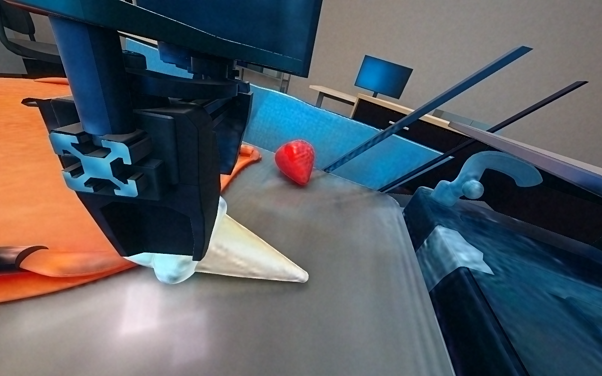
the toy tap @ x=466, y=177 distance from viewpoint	167 mm.
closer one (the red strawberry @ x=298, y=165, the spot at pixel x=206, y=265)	The spot at pixel x=206, y=265.
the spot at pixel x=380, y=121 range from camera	1249 mm.
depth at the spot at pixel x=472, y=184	157 mm.
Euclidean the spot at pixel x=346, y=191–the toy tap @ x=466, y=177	103 mm.
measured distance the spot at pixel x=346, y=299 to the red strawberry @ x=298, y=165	119 mm.
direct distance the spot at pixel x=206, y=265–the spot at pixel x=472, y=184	189 mm.
